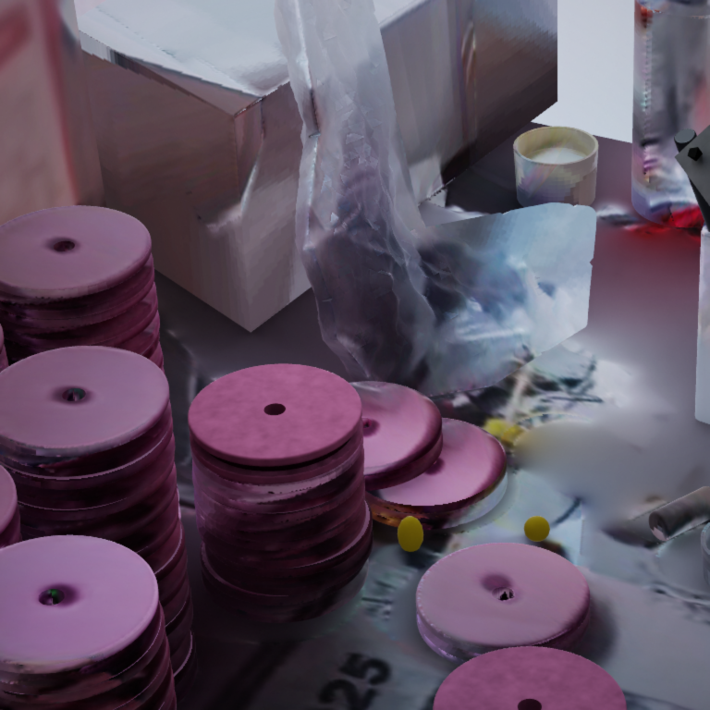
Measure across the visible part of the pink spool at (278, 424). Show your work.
Actual size ≈ 8.7 cm
Edge pixels: (188, 424), (363, 424)
Size in pixels = 363 - 188 = 175 px
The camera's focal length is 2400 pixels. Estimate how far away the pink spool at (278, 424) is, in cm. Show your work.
Distance from the camera = focal length · actual size / size in pixels = 2400 · 8.7 / 175 = 119.3 cm
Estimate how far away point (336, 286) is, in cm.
133.3
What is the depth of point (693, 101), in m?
1.503
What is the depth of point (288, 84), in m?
1.426
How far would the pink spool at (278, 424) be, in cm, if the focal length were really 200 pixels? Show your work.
Distance from the camera = focal length · actual size / size in pixels = 200 · 8.7 / 175 = 9.9 cm
